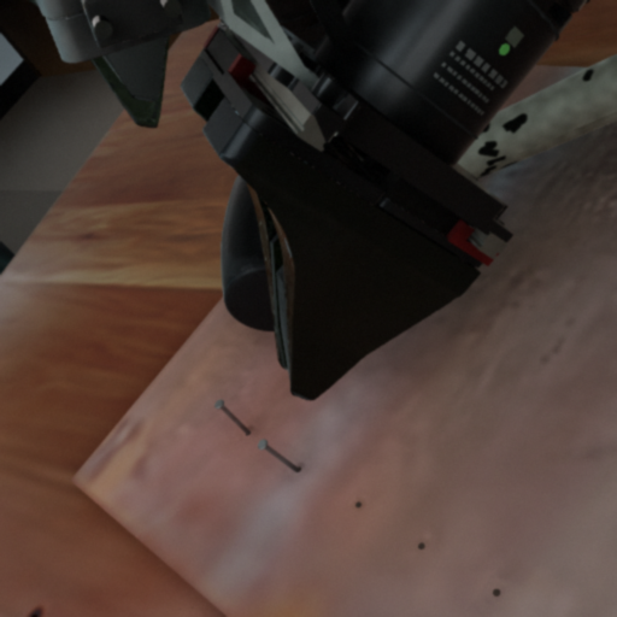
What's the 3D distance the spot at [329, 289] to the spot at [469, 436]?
96 mm.
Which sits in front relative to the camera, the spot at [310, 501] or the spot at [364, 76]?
The spot at [364, 76].
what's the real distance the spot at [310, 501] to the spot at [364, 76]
179 mm.
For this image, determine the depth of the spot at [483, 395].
320 mm.
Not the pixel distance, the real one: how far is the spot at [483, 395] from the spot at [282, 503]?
95 mm.
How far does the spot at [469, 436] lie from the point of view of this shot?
311 mm.
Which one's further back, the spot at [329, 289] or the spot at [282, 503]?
The spot at [282, 503].
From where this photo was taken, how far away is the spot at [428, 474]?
309 mm.
